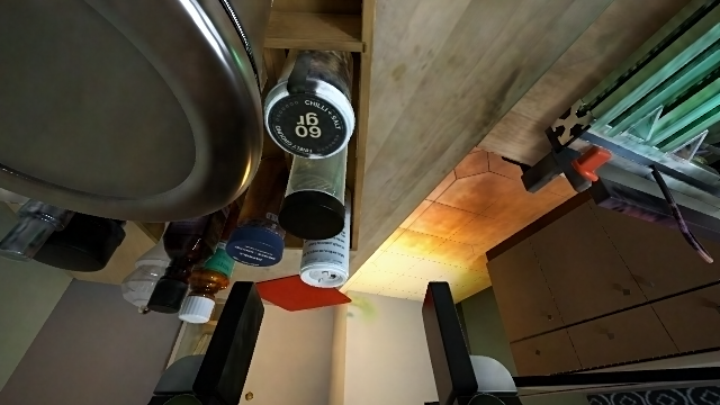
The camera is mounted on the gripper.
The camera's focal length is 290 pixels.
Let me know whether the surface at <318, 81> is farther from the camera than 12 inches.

No.

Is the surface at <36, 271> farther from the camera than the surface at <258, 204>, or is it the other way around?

The surface at <36, 271>.

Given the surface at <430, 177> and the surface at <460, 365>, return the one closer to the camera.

The surface at <460, 365>.

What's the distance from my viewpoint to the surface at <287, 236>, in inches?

Roughly 15.4 inches.

